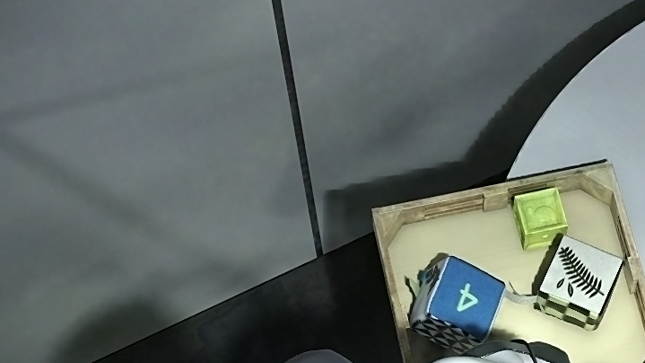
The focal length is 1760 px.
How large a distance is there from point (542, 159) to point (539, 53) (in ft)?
1.577

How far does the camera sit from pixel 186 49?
2194mm

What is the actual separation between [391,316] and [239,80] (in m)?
0.738

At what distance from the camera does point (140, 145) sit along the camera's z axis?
2351mm

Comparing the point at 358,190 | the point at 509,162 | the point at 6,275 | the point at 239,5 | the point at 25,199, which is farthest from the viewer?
the point at 509,162

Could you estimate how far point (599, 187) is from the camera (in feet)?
7.054

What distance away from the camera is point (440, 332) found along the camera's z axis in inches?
81.70

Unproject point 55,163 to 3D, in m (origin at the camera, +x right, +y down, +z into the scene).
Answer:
(-0.346, -0.023, 2.293)

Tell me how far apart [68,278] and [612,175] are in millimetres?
872

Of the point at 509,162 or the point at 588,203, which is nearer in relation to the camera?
the point at 588,203

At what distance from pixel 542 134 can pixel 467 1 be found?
0.275 metres

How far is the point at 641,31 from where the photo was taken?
7.486 feet

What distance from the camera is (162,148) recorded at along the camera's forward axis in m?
2.388

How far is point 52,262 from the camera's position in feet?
8.317

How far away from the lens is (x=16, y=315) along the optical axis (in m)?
2.633

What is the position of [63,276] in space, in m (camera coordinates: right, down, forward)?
(-0.379, 0.139, 2.589)

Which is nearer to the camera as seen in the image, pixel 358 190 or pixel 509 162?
pixel 358 190

